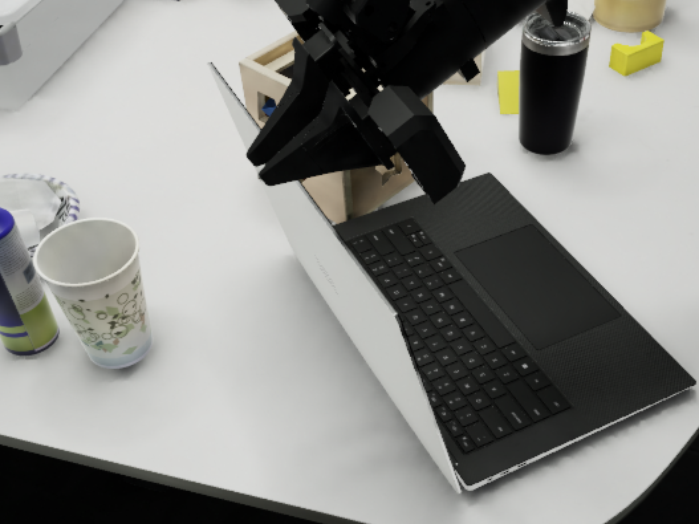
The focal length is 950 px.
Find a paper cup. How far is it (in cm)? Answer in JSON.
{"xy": [109, 272], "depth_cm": 86.0}
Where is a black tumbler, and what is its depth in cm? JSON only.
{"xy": [541, 64], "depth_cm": 97.3}
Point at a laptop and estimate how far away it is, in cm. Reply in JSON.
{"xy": [532, 327], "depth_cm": 85.7}
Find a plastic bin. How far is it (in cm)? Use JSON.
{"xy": [4, 52], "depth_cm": 109.0}
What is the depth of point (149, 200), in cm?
102.8
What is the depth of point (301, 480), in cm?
76.8
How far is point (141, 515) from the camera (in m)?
1.579
